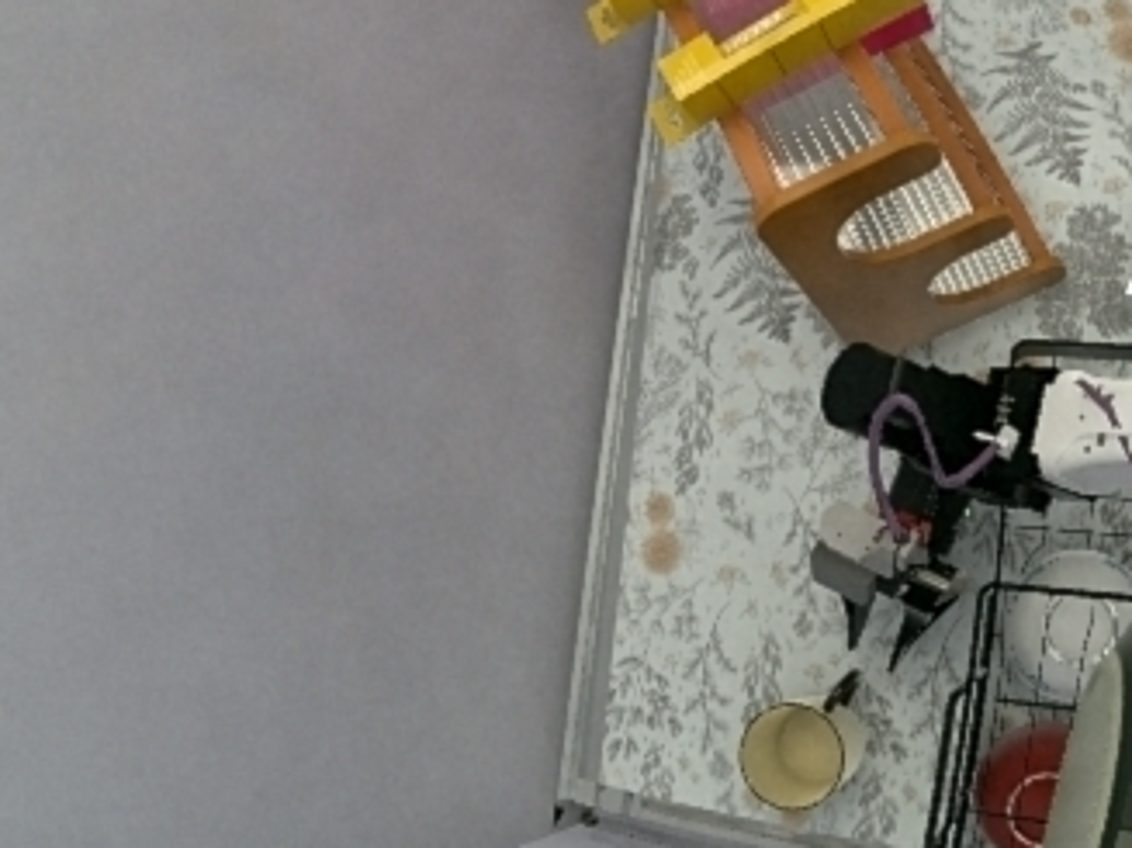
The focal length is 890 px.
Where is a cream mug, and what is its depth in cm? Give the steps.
Pixel: (791, 763)
Edge pixels: (744, 778), (861, 725)
Size in pixels = sqrt((861 - 744)^2 + (778 - 725)^2) = 128 px
Physical size ≈ 10.1 cm
Depth = focal length * physical size / size in pixels = 890 * 10.1 / 128 = 70.2 cm
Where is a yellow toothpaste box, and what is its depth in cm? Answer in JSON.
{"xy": [832, 8], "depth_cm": 43.0}
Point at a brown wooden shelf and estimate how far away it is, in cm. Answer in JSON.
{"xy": [836, 195], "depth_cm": 45.4}
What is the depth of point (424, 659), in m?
0.649
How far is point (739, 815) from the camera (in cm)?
74.0
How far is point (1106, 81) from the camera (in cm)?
64.9
